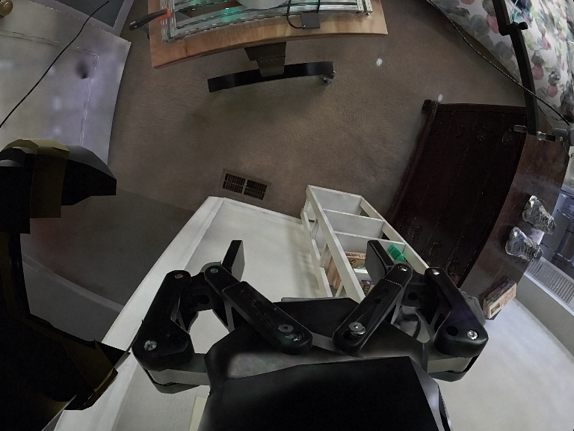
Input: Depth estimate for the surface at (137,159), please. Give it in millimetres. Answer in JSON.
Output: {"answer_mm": 1256}
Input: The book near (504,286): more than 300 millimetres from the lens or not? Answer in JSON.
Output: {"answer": true}
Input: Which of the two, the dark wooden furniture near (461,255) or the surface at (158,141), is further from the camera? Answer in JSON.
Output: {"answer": "surface at (158,141)"}
